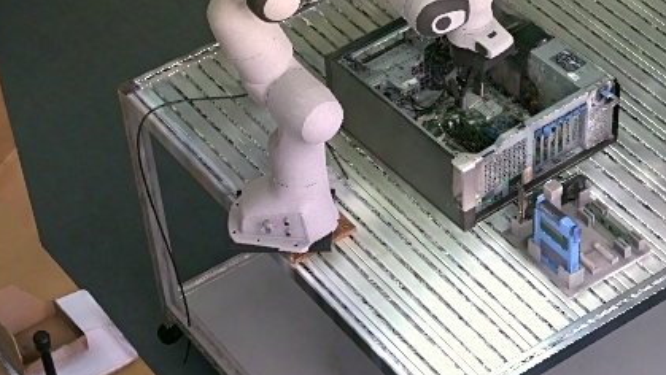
**Question:** How far is the hard drive @ (549, 229) from me, looking through this camera?
1. 3.5 m 2. 0.7 m 3. 1.6 m
**Answer:** 1

**Question:** Which is the far one, the grey parts holder @ (617, 253) or pixel (30, 118)?
1. pixel (30, 118) 2. the grey parts holder @ (617, 253)
**Answer:** 1

**Question:** In the actual world, the hard drive @ (549, 229) is how far from the grey parts holder @ (617, 253)?
1. 0.1 m 2. 0.2 m 3. 0.3 m
**Answer:** 2

